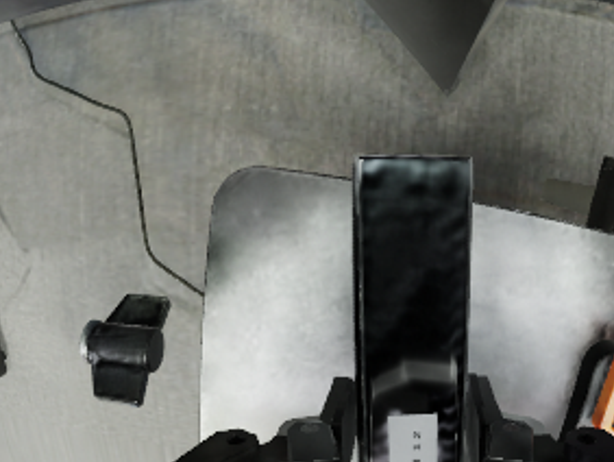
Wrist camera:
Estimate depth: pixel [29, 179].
About 111.2 cm
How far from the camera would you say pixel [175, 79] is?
About 101.2 cm
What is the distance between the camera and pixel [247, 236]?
About 19.4 cm
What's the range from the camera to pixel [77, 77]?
About 105.8 cm
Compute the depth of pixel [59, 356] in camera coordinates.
About 115.1 cm
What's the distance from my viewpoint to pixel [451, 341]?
About 11.2 cm
